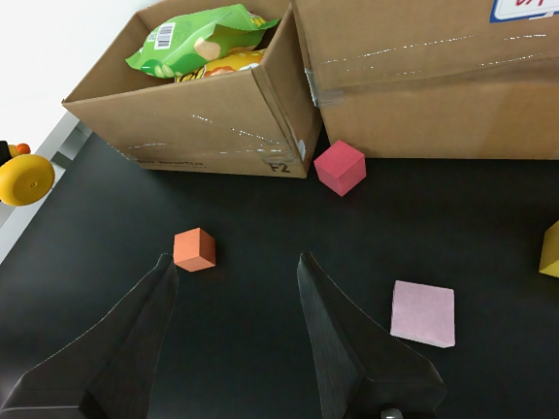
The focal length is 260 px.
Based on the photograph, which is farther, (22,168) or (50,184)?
(50,184)

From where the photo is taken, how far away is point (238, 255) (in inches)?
11.67

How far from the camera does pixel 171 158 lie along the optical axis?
365 millimetres

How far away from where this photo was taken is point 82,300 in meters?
0.34

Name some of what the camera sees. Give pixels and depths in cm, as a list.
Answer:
- light pink cube (411, 317): 19.3 cm
- orange cube (196, 253): 27.2 cm
- green snack bag (214, 36): 28.0 cm
- yellow rubber duck (14, 186): 19.0 cm

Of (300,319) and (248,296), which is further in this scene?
(248,296)

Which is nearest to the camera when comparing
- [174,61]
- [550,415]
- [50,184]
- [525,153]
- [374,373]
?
[374,373]

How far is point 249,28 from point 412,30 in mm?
236

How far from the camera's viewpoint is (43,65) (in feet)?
1.89

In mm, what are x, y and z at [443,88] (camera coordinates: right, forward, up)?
(116, 206, 87)

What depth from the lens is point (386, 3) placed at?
15.9 centimetres

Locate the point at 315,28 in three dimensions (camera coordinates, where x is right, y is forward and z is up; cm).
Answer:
(2.3, 18.3, 12.4)

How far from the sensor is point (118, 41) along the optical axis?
1.206ft

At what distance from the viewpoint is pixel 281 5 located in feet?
1.12

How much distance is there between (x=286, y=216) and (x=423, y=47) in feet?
0.61

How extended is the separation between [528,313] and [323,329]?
7.45 inches

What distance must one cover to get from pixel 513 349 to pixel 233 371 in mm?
212

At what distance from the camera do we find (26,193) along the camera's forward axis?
8.00 inches
